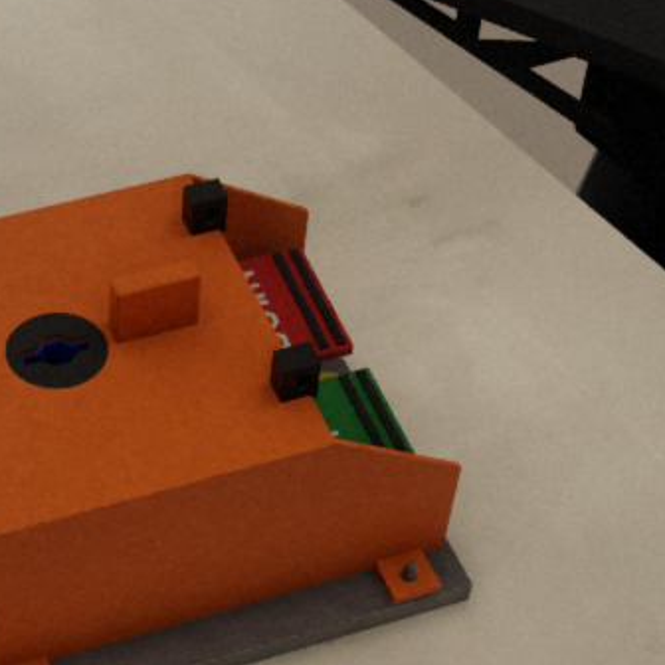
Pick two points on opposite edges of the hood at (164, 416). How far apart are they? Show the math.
Real size: about 18.8 cm
Endpoints: (100, 194), (222, 611)
Size in pixels = sqrt((222 - 100)^2 + (611 - 194)^2) = 434 px
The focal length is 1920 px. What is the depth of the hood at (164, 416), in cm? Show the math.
Distance from the camera = focal length * real size / size in pixels = 1920 * 18.8 / 434 = 83.2 cm
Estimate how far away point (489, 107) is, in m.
2.180
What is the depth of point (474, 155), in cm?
101.5
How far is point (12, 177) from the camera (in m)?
1.004
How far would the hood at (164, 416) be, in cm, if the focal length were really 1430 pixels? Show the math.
Distance from the camera = focal length * real size / size in pixels = 1430 * 18.8 / 434 = 61.9 cm
